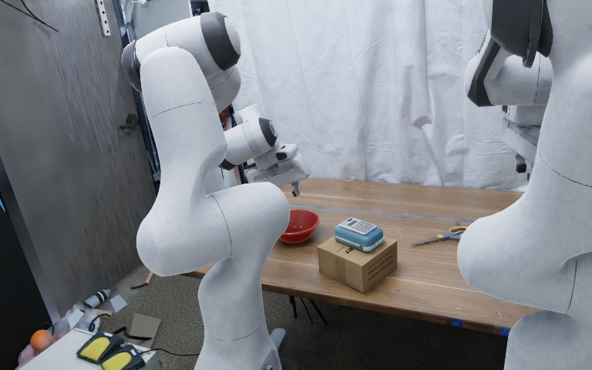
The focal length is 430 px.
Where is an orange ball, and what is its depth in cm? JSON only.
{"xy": [42, 335], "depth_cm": 208.1}
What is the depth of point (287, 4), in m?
1.57
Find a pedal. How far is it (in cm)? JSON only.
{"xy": [92, 348], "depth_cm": 174.8}
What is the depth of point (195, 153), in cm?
65.2
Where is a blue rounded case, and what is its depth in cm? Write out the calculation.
Location: (371, 239)
Edge pixels: (334, 238), (383, 240)
Size in the image = sqrt((383 - 334)^2 + (240 - 238)^2) = 49 px
Physical size ≈ 12.8 cm
Distance = focal length * physical size / size in the image = 430 * 12.8 / 49 = 112.3 cm
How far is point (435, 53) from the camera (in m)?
1.46
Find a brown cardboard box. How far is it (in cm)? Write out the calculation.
Location: (378, 266)
Edge pixels: (318, 265), (396, 265)
Size in the image = 396 - 318 = 78 px
Physical size ≈ 20.9 cm
Distance = focal length * physical size / size in the image = 430 * 20.9 / 78 = 115.2 cm
